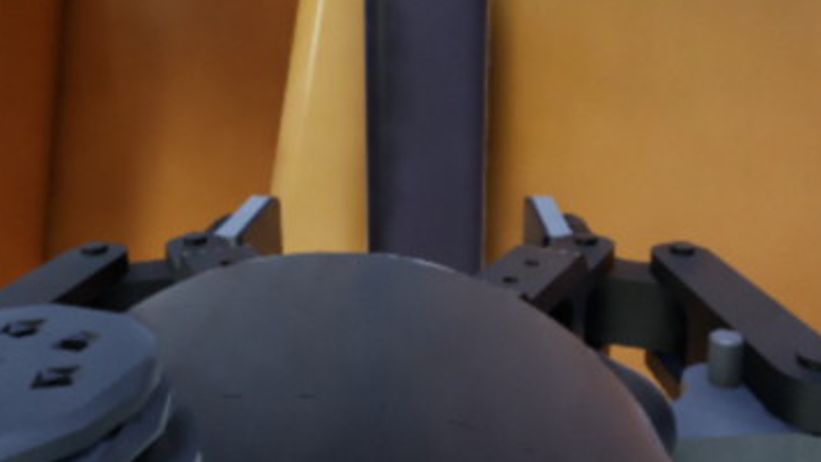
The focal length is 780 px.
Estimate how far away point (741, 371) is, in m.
0.116
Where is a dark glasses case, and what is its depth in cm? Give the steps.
Location: (433, 77)
Opposite edges: (365, 102), (487, 102)
Size in pixels = 487 - 365 = 122 px
Actual size ~ 3.8 cm
Distance from the camera = focal length * actual size / size in pixels = 780 * 3.8 / 122 = 24.3 cm
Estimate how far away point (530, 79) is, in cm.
25.7
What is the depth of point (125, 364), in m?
0.018
